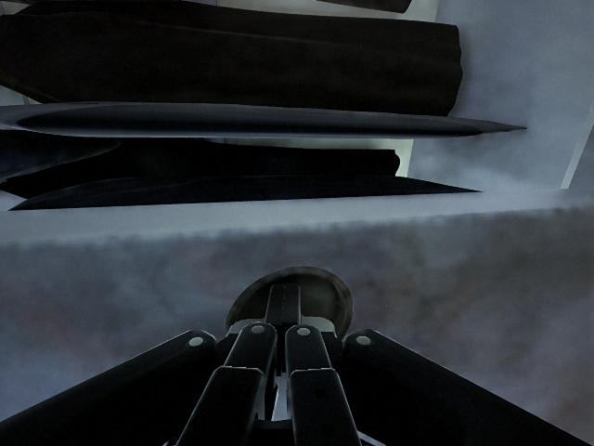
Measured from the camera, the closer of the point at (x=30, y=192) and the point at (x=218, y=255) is the point at (x=218, y=255).
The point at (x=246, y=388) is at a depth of 6.3 cm.
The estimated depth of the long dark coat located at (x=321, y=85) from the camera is 51.7 cm.
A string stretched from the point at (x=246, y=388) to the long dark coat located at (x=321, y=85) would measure 53.8 cm.
